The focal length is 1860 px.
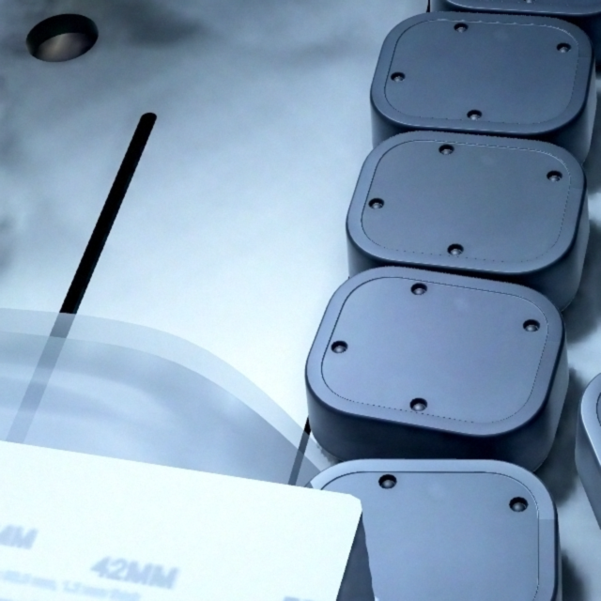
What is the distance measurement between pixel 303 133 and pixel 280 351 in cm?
8.4

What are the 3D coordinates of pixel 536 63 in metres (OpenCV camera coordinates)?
(0.067, -0.067, 0.527)

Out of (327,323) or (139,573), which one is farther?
(327,323)

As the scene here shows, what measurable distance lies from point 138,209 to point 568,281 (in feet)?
0.42

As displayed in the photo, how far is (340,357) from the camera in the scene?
0.46 metres

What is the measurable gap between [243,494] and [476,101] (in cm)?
20.3

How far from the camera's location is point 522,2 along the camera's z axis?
21.49 inches

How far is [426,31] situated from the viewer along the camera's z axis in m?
0.54

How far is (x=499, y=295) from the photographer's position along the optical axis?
1.546 ft

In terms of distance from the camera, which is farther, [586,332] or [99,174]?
[99,174]

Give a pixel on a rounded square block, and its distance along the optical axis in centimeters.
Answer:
(428, 91), 52.5 centimeters

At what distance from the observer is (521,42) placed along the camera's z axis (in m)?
0.53

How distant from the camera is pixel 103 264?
522 millimetres

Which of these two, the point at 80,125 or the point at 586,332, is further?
the point at 80,125

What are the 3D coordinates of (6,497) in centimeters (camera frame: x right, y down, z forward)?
(-5.6, 3.8, 35.5)

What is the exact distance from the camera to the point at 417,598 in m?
0.41

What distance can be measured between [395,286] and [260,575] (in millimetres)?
153

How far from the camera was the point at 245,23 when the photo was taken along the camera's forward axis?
0.58m
